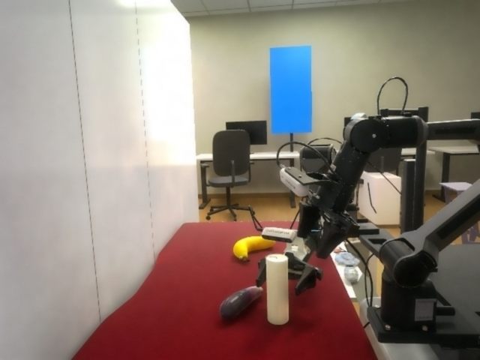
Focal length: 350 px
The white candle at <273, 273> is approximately 0.047 metres in width.
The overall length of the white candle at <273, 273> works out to 0.158 metres.
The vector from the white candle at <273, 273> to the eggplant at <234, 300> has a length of 0.125 metres.
